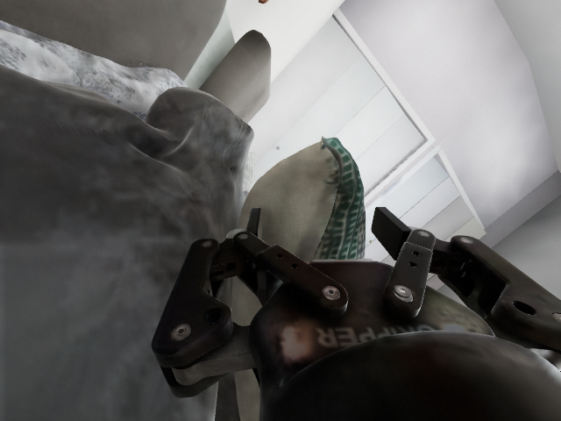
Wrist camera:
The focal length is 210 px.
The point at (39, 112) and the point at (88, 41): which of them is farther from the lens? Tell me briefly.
Farther: the point at (88, 41)
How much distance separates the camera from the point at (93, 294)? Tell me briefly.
Estimated at 0.108 m.
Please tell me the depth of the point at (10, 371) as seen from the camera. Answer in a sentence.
The depth is 0.074 m.
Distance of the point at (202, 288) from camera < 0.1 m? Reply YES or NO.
YES
